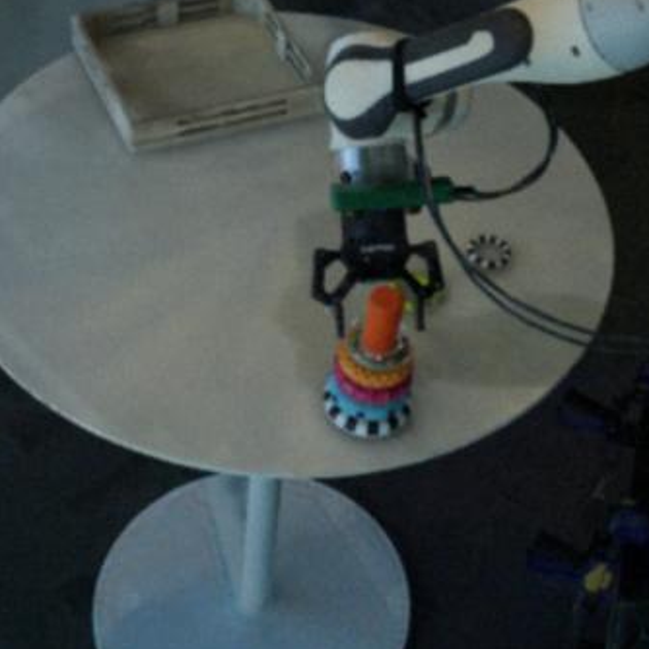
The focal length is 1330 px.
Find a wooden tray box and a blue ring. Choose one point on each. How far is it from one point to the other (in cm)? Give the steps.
Wooden tray box: pixel (224, 63), depth ≈ 206.0 cm
Blue ring: pixel (370, 410), depth ≈ 154.8 cm
Offset across the image ≈ 52.6 cm
Depth offset = 206.0 − 154.8 = 51.2 cm
Distance = √(offset across the image² + depth offset²) = √(52.6² + 51.2²) = 73.4 cm
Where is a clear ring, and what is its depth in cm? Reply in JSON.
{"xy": [358, 323], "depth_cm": 153.5}
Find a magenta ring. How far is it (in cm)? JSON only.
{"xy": [391, 393], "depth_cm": 153.8}
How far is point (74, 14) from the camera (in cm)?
201.5
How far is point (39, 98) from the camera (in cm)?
194.7
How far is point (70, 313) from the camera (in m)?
1.656
